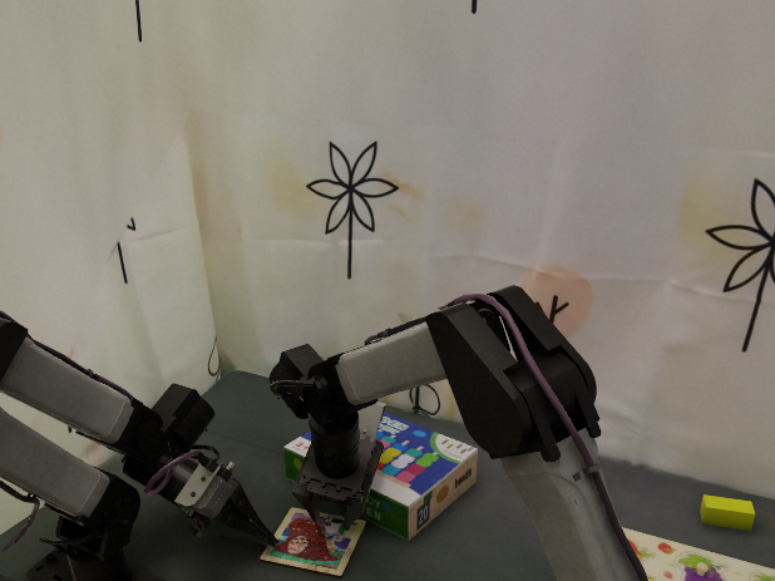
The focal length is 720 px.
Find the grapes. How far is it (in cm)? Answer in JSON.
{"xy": [697, 569], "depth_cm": 84.0}
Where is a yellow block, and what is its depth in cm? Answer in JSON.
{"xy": [741, 518], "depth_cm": 91.4}
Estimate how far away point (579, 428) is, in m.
0.563
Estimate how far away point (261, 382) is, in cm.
134.5
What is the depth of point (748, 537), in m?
0.909
